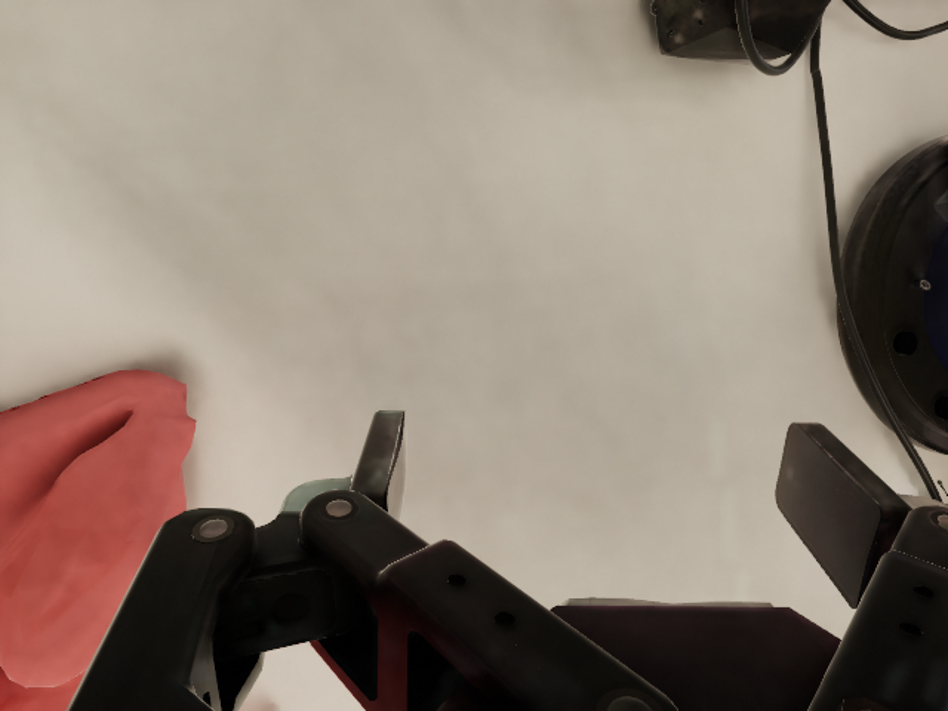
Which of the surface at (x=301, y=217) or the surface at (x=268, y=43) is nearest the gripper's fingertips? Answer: It's the surface at (x=301, y=217) that's closer.
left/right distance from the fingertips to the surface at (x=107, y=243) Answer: Best guess: 155 mm left.
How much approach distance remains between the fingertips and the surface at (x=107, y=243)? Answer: 90 mm from the fingertips.
